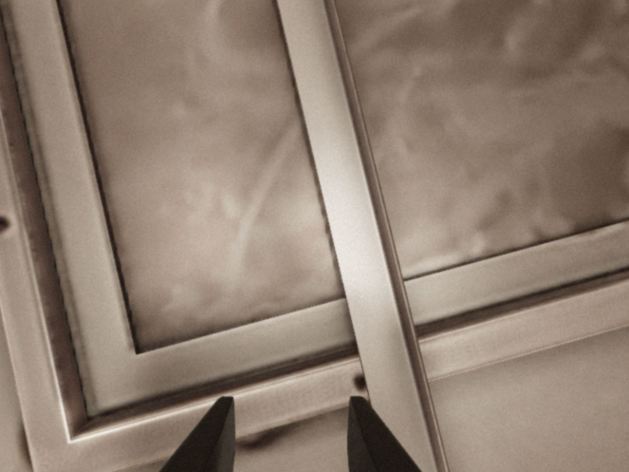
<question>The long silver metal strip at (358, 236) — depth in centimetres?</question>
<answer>About 17.1 centimetres.</answer>
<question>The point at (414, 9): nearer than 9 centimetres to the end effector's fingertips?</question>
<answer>No.</answer>
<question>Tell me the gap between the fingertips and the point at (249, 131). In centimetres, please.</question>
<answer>About 12.2 centimetres.</answer>
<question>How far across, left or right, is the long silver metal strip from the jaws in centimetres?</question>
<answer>Right: 2.4 centimetres.</answer>
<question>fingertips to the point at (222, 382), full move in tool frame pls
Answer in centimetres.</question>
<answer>Left: 2.9 centimetres, then down: 5.0 centimetres, then forward: 6.8 centimetres.</answer>
